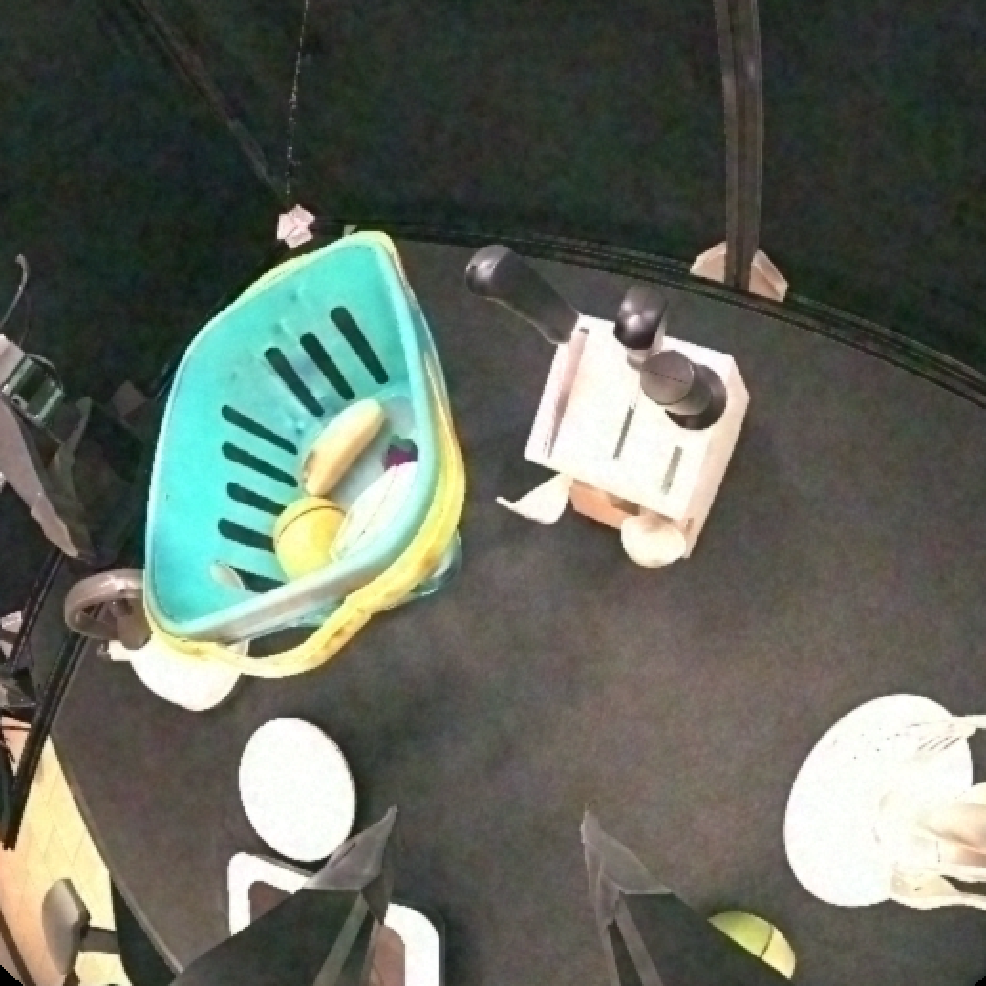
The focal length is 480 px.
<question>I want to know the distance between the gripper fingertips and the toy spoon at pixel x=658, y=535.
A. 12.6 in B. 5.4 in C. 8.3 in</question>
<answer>B.</answer>
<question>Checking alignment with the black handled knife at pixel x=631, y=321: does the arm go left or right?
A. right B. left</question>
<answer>A.</answer>
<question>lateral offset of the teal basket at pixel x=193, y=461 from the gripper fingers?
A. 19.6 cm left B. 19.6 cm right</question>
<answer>A.</answer>
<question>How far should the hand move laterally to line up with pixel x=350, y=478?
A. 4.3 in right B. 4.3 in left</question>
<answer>B.</answer>
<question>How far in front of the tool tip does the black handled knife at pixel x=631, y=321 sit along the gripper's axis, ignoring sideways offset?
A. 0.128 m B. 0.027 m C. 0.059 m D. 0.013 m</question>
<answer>C.</answer>
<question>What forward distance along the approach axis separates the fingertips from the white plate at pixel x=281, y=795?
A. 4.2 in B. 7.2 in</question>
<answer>A.</answer>
